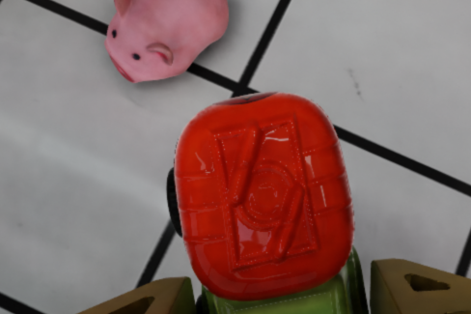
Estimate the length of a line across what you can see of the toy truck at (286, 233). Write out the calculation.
Real span ≈ 2.4 cm
Opposite edges: (187, 254), (354, 219)
Span in pixels = sqrt((354 - 187)^2 + (254 - 219)^2) = 171 px
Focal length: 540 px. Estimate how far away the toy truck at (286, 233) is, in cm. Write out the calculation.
Distance from the camera = focal length * real span / span in pixels = 540 * 2.4 / 171 = 7.6 cm
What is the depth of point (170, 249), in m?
0.19
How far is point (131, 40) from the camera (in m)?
0.18
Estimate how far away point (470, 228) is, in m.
0.20
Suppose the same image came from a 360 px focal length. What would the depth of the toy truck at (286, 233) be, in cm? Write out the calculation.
Distance from the camera = focal length * real span / span in pixels = 360 * 2.4 / 171 = 5.1 cm
